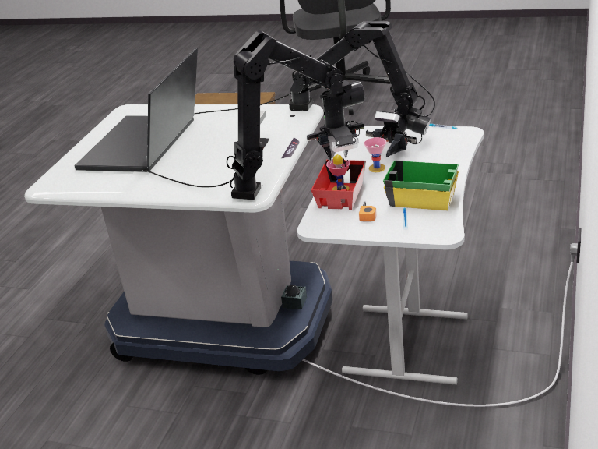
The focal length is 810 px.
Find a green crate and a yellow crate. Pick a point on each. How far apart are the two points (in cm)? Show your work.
Green crate: pixel (403, 171), depth ≈ 236.2 cm
Yellow crate: pixel (443, 196), depth ≈ 223.2 cm
Difference in the image plane ≈ 12.2 cm
Depth difference = 236.2 − 223.2 = 13.0 cm
Straight-line distance = √(difference in the image plane² + depth difference²) = √(12.2² + 13.0²) = 17.8 cm
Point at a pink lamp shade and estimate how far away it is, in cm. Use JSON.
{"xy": [381, 146], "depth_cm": 245.1}
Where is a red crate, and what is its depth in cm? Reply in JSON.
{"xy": [328, 181], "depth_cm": 246.0}
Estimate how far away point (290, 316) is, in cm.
278.7
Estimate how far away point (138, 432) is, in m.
2.593
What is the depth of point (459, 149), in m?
2.574
